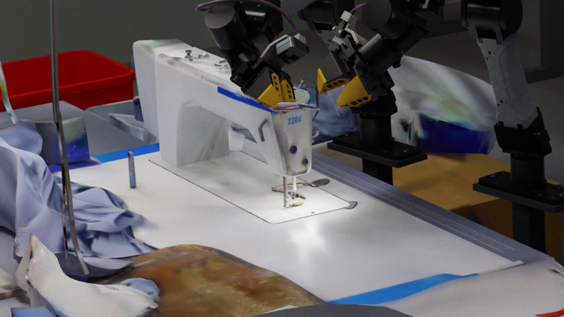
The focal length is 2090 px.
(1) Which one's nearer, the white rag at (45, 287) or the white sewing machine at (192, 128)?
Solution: The white rag.
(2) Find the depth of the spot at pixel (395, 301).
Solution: 3.37 metres.
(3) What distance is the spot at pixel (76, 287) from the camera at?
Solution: 3.39 metres.
